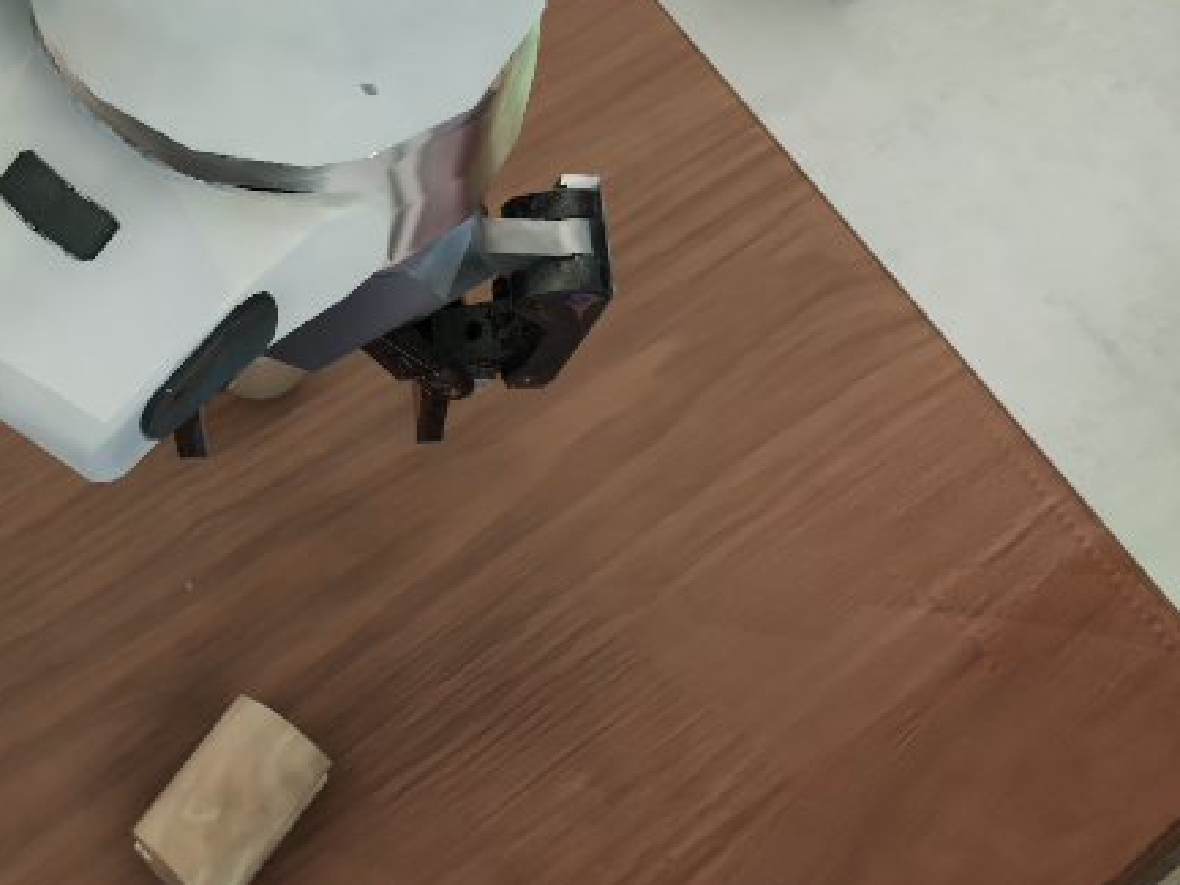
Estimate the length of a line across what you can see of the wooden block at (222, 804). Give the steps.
Actual span: about 3.3 cm
Opposite edges: (179, 770), (275, 847)
Span in pixels = sqrt((275 - 179)^2 + (847 - 770)^2) = 123 px
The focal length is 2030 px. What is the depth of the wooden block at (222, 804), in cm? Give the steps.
Distance = focal length * actual span / span in pixels = 2030 * 3.3 / 123 = 54.5 cm
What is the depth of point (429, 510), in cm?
61.0
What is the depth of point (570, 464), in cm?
62.3
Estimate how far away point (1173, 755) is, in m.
0.623
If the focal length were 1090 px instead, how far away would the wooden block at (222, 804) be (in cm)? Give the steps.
Distance = focal length * actual span / span in pixels = 1090 * 3.3 / 123 = 29.2 cm
